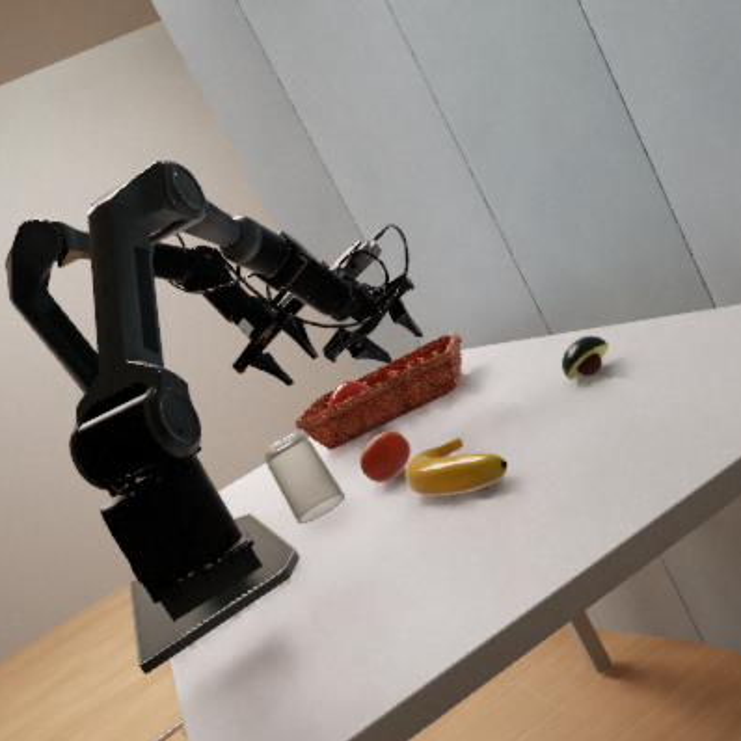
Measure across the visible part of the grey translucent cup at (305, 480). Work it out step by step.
True span ≈ 10.5 cm
Edges: (281, 439), (324, 513)
Span in the image = sqrt((324 - 281)^2 + (513 - 439)^2) = 86 px
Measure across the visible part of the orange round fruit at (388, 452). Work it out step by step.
True span ≈ 6.4 cm
Edges: (365, 476), (403, 437)
Span in the image = sqrt((403 - 365)^2 + (476 - 437)^2) = 54 px
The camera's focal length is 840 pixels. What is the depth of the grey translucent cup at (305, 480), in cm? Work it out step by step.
Distance from the camera = focal length * true span / span in the image = 840 * 10.5 / 86 = 102.6 cm
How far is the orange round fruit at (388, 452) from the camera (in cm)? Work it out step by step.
Distance from the camera = focal length * true span / span in the image = 840 * 6.4 / 54 = 99.6 cm
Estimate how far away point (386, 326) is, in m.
1.98
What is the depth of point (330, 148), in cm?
176.6
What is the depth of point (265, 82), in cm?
182.3
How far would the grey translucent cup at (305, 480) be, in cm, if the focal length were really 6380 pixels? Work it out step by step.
Distance from the camera = focal length * true span / span in the image = 6380 * 10.5 / 86 = 779.0 cm
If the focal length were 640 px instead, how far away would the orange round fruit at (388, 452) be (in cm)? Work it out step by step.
Distance from the camera = focal length * true span / span in the image = 640 * 6.4 / 54 = 75.9 cm
